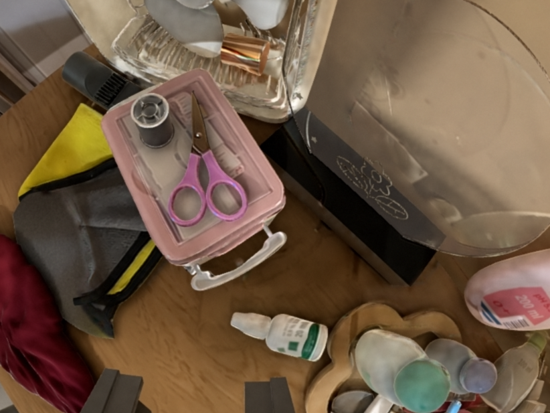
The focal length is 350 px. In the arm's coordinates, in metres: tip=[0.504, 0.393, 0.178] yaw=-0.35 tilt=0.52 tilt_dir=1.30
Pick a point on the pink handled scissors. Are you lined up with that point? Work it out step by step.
Pink handled scissors: at (204, 151)
Spot straight below the gripper: (232, 321)
Gap right in the image ≈ -0.015 m
Gap up in the image ≈ 0.120 m
Image right, in the arm's axes = (cos(yaw), sin(yaw)) = (cos(-0.35), sin(-0.35)) = (0.939, -0.343)
Image up, in the arm's axes = (-sin(yaw), cos(yaw)) = (0.343, 0.939)
Move = gap right × image right + gap up × image up = -0.015 × (0.939, -0.343) + 0.120 × (0.343, 0.939) = (0.027, 0.118) m
Target = tip + move = (0.504, 0.393) + (0.027, 0.118) = (0.531, 0.511) m
Length of the move = √(0.027² + 0.118²) = 0.121 m
Lined up (within 0.02 m)? 0.121 ≥ 0.02, so no
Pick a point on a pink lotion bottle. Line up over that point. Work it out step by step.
Pink lotion bottle: at (492, 289)
Spot straight below the gripper: (232, 321)
Gap right in the image ≈ 0.212 m
Gap up in the image ≈ 0.010 m
Image right, in the arm's axes = (cos(yaw), sin(yaw)) = (cos(-0.35), sin(-0.35)) = (0.939, -0.343)
Image up, in the arm's axes = (-sin(yaw), cos(yaw)) = (0.343, 0.939)
Move = gap right × image right + gap up × image up = 0.212 × (0.939, -0.343) + 0.010 × (0.343, 0.939) = (0.202, -0.063) m
Target = tip + move = (0.504, 0.393) + (0.202, -0.063) = (0.706, 0.330) m
Length of the move = √(0.202² + (-0.063)²) = 0.212 m
Already lined up (within 0.02 m)? 0.212 ≥ 0.02, so no
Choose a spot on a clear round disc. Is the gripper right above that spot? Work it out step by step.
Clear round disc: at (407, 97)
Spot straight below the gripper: (232, 321)
Gap right in the image ≈ 0.097 m
Gap up in the image ≈ 0.124 m
Image right, in the arm's axes = (cos(yaw), sin(yaw)) = (cos(-0.35), sin(-0.35)) = (0.939, -0.343)
Image up, in the arm's axes = (-sin(yaw), cos(yaw)) = (0.343, 0.939)
Move = gap right × image right + gap up × image up = 0.097 × (0.939, -0.343) + 0.124 × (0.343, 0.939) = (0.134, 0.083) m
Target = tip + move = (0.504, 0.393) + (0.134, 0.083) = (0.638, 0.476) m
Length of the move = √(0.134² + 0.083²) = 0.158 m
Lined up (within 0.02 m)? 0.158 ≥ 0.02, so no
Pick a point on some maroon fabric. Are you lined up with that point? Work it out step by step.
Maroon fabric: at (15, 290)
Spot straight below the gripper: (232, 321)
Gap right in the image ≈ -0.196 m
Gap up in the image ≈ 0.008 m
Image right, in the arm's axes = (cos(yaw), sin(yaw)) = (cos(-0.35), sin(-0.35)) = (0.939, -0.343)
Image up, in the arm's axes = (-sin(yaw), cos(yaw)) = (0.343, 0.939)
Move = gap right × image right + gap up × image up = -0.196 × (0.939, -0.343) + 0.008 × (0.343, 0.939) = (-0.181, 0.075) m
Target = tip + move = (0.504, 0.393) + (-0.181, 0.075) = (0.323, 0.468) m
Length of the move = √((-0.181)² + 0.075²) = 0.196 m
Lined up (within 0.02 m)? 0.196 ≥ 0.02, so no
